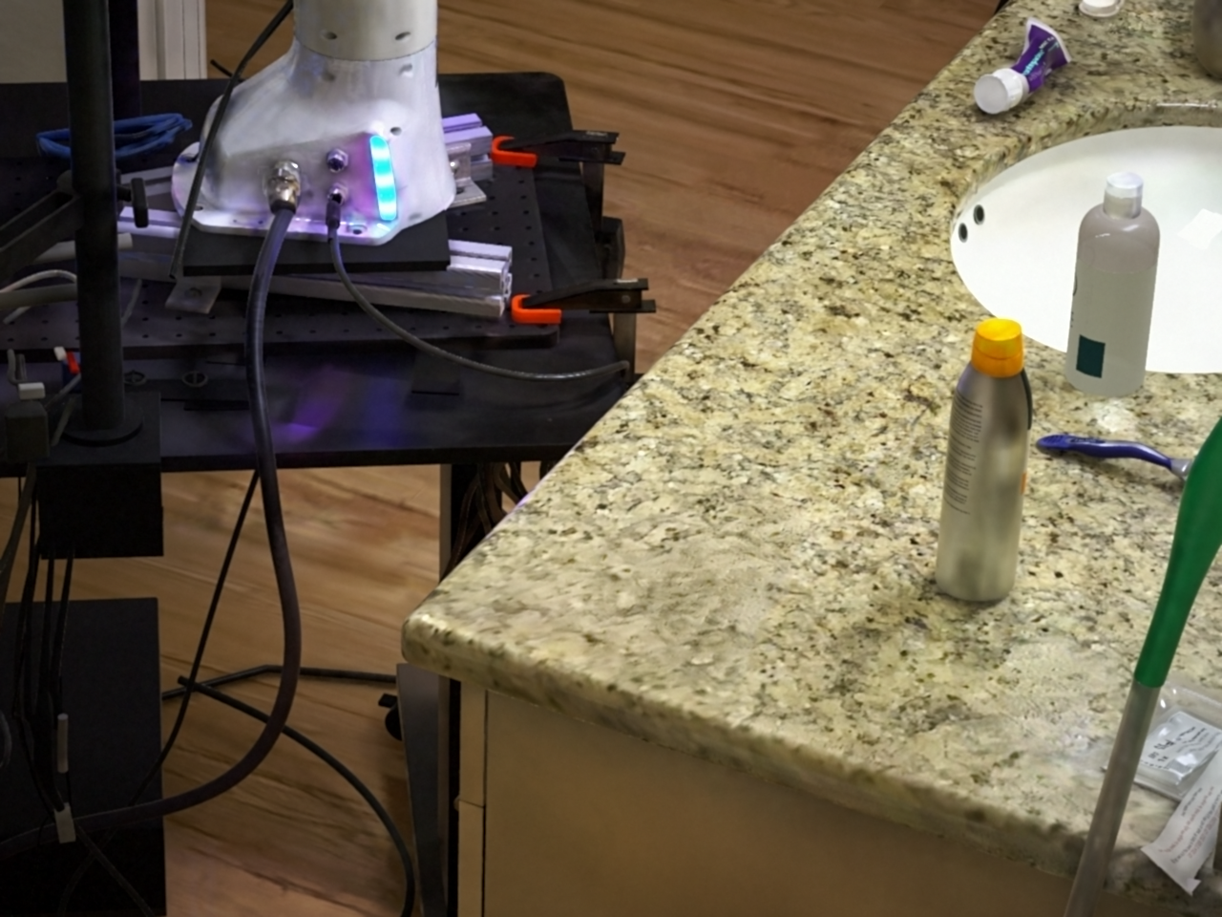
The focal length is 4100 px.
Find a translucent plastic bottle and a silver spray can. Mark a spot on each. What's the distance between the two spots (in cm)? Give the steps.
Translucent plastic bottle: pixel (1110, 354), depth ≈ 286.5 cm
Silver spray can: pixel (978, 506), depth ≈ 262.5 cm
Gap in the image plane ≈ 15.4 cm
Depth gap = 286.5 - 262.5 = 24.0 cm
Straight-line distance = √(gap in the image plane² + depth gap²) = √(15.4² + 24.0²) = 28.5 cm
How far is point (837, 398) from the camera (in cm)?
287.4
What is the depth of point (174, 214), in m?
3.196
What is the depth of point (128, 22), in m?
3.351
